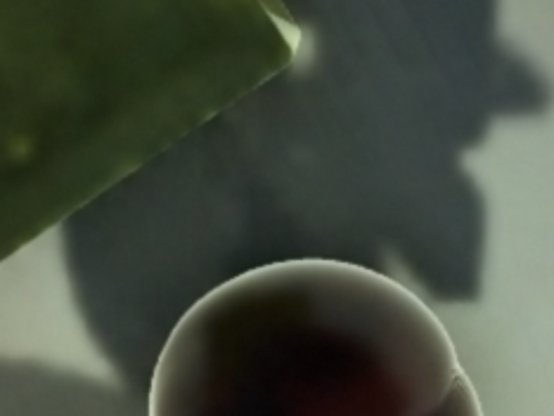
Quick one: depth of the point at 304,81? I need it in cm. roughly 22.2 centimeters
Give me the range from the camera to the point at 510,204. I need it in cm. roughly 22.5 centimeters
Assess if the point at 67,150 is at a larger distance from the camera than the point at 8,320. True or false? false
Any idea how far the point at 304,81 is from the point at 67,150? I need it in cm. roughly 6.0 centimeters
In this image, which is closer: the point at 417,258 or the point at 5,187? the point at 5,187
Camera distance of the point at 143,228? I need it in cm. roughly 22.8 centimeters
